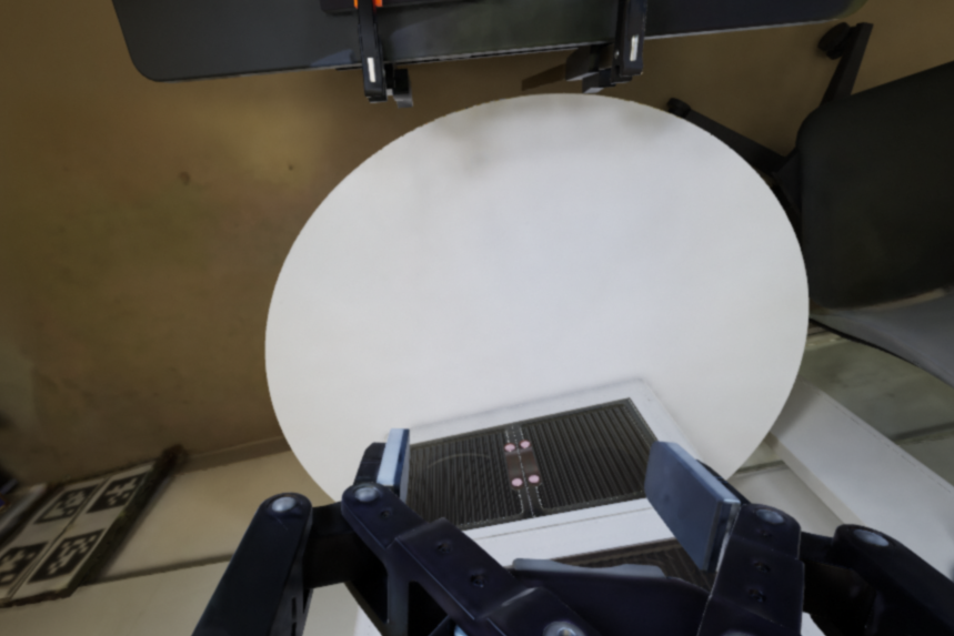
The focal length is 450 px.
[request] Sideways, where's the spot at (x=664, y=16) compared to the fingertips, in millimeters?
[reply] For the spot at (x=664, y=16): 160 millimeters right.
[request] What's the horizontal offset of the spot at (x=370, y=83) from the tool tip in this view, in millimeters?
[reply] From here, 83 millimeters left.
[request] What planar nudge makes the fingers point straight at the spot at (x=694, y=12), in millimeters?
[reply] 184 millimeters right and 253 millimeters up in the gripper's frame.
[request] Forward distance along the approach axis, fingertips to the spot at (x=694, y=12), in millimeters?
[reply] About 286 millimeters along the axis.
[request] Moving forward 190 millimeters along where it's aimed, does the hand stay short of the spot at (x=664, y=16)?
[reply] Yes.
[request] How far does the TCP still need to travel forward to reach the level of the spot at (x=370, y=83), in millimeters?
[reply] Something like 249 millimeters.
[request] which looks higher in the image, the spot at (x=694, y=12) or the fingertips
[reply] The spot at (x=694, y=12) is higher in the image.
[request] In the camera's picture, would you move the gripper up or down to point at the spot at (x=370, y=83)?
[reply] The answer is up.
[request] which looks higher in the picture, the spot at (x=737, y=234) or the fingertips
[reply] The spot at (x=737, y=234) is higher in the picture.
